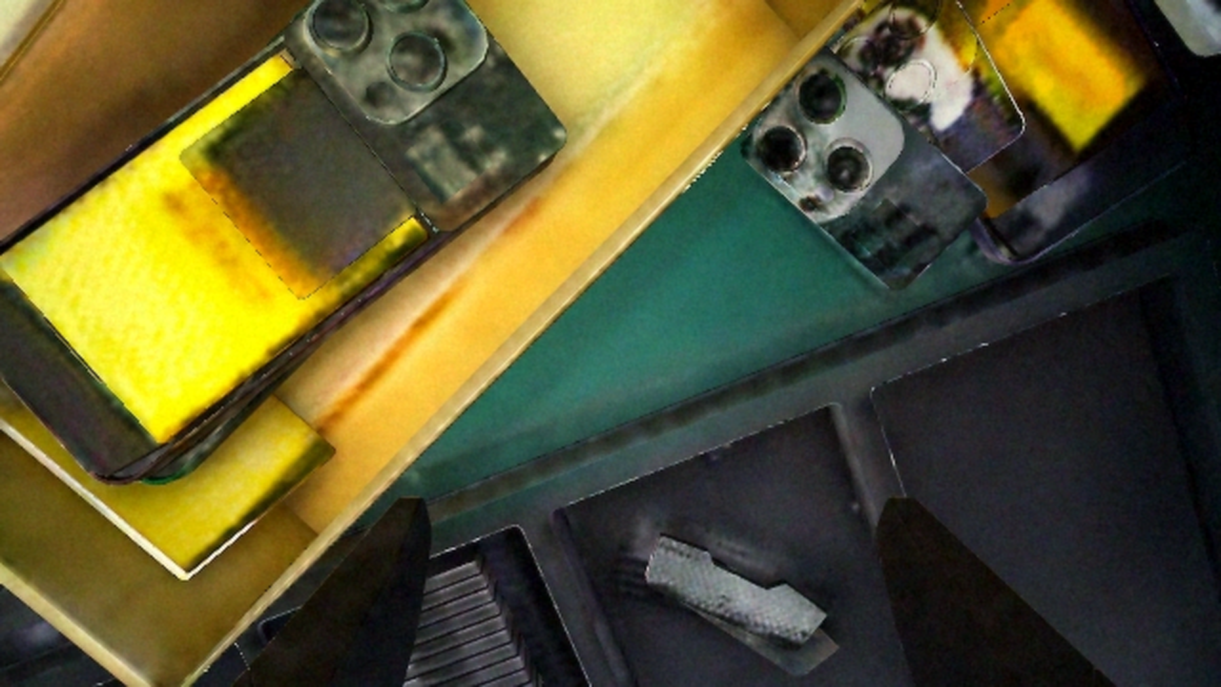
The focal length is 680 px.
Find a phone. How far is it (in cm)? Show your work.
Pixel: (92, 302)
Edges: (22, 400), (490, 34)
Span in the image = √((490 - 22)² + (400 - 34)²) = 594 px
Actual span ≈ 15.5 cm
Distance = focal length · actual span / span in the image = 680 · 15.5 / 594 = 17.7 cm
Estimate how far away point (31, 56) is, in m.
0.146
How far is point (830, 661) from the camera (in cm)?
24.0
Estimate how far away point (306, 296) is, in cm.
18.1
